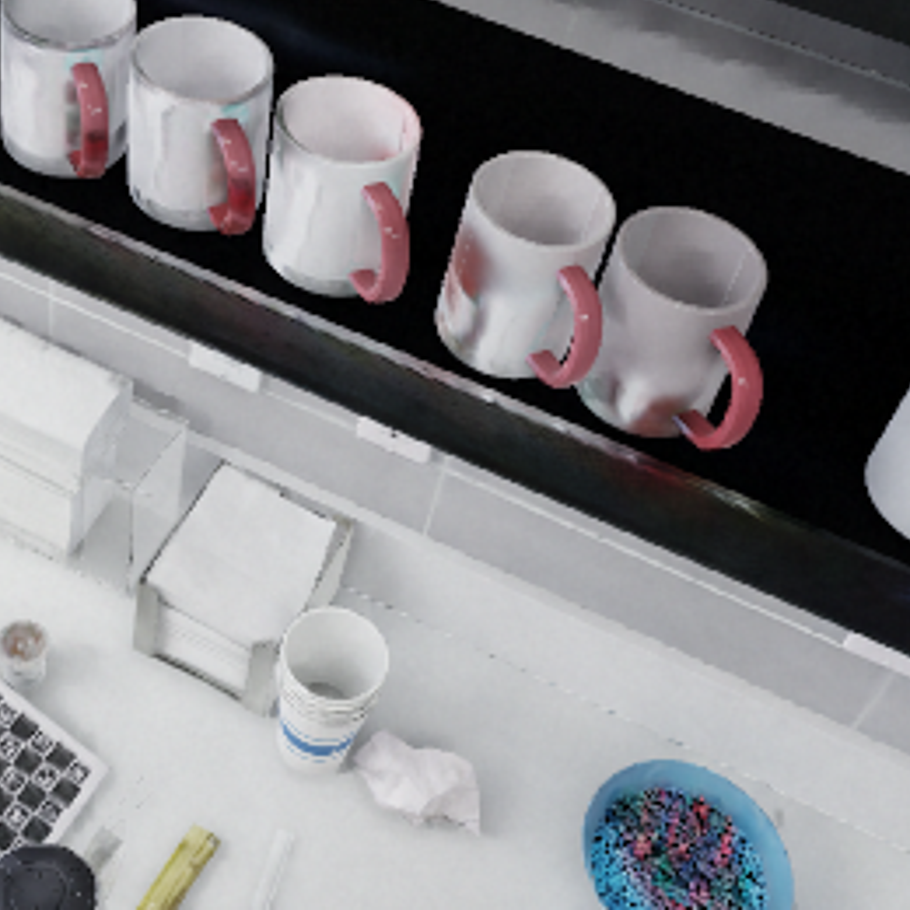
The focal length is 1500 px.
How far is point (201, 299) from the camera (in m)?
0.819
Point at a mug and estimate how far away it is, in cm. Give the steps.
Position in the image: (512, 316)
Opposite edges: (509, 377), (551, 154)
Apparent size = sqrt((551 - 509)^2 + (377 - 154)^2) = 227 px
Physical size ≈ 11.6 cm
Depth = focal length * physical size / apparent size = 1500 * 11.6 / 227 = 76.7 cm
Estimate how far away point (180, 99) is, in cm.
76.9
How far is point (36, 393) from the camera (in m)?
1.340
